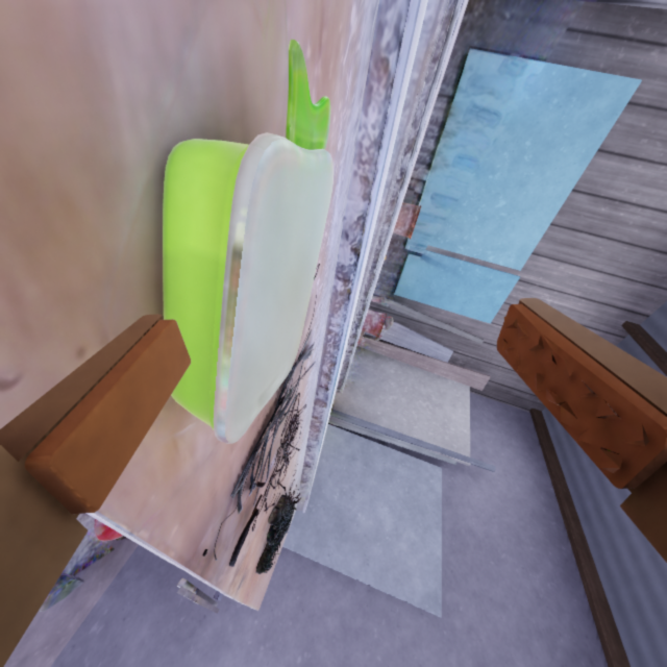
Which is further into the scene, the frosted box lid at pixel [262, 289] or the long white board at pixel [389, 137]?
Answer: long white board
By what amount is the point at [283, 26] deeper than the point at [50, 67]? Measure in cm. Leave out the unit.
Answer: 10
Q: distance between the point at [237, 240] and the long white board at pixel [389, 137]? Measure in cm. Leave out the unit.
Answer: 41
